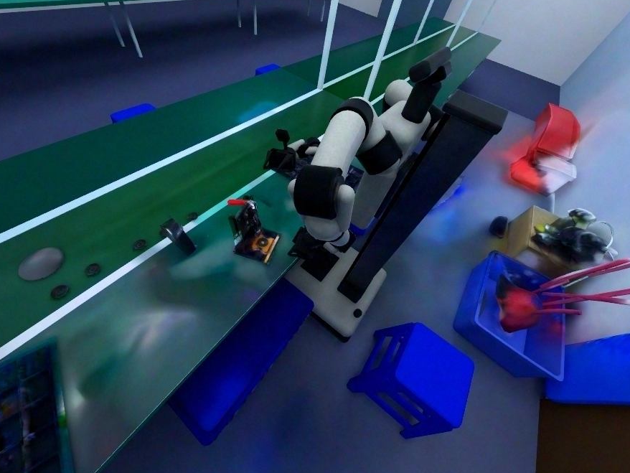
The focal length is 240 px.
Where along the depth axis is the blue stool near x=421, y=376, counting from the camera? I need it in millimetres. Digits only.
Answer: 939
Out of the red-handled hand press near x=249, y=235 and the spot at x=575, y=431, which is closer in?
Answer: red-handled hand press near x=249, y=235
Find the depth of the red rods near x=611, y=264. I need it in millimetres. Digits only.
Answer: 1238
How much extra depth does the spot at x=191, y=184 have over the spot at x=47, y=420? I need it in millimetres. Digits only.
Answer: 450
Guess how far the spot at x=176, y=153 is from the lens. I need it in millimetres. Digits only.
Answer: 1103
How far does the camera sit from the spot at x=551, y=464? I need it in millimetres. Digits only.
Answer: 1179
